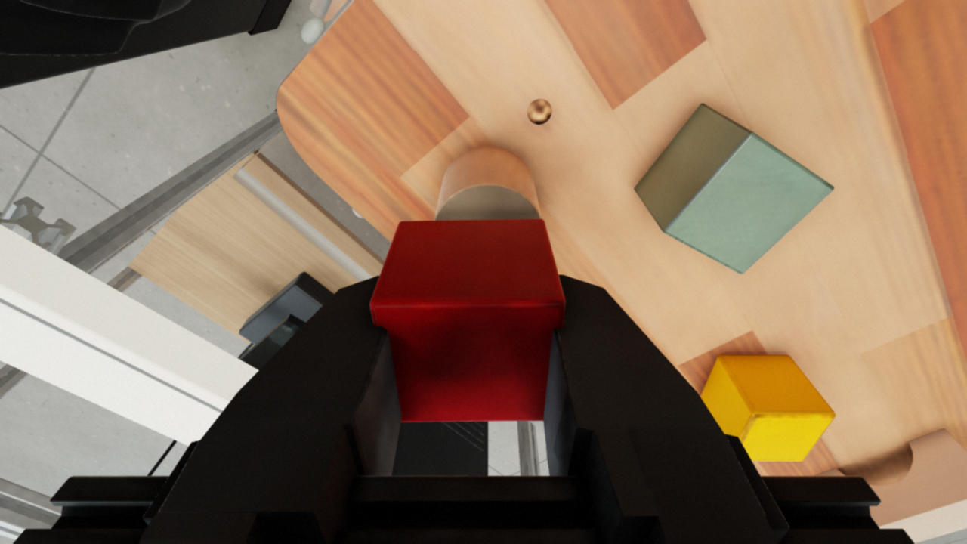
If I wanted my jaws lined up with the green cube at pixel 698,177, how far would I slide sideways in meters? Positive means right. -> +0.056
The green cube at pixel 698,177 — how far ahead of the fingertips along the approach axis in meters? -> 0.034
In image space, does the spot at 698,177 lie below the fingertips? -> no
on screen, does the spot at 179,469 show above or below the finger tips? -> below
